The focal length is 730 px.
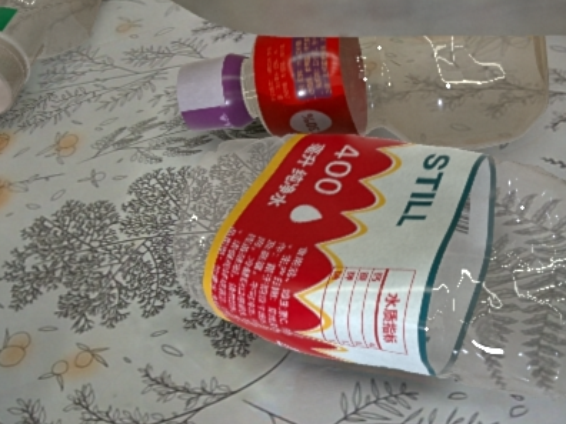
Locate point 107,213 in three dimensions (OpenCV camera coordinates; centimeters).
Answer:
(-7.5, 0.1, 31.0)

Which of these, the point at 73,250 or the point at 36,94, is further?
the point at 36,94

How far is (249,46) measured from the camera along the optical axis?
1.229 ft

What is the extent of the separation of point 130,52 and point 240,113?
4.99 inches

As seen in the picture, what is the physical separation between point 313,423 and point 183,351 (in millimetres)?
54

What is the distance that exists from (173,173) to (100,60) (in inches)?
4.53

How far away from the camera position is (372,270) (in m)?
0.203

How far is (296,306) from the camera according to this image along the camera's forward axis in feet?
0.678

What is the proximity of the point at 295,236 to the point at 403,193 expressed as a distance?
0.037 metres

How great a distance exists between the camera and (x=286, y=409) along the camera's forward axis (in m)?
0.232

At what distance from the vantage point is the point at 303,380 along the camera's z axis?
0.238 m

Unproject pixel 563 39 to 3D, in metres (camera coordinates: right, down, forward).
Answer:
(0.122, -0.076, 0.327)

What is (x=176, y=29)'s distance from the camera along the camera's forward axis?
1.317 ft

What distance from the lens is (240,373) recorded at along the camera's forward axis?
244mm

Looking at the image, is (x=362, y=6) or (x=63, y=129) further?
(x=63, y=129)

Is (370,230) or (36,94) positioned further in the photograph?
(36,94)

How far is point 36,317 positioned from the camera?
0.277m

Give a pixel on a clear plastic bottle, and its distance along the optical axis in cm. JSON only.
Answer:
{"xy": [47, 2], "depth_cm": 37.2}
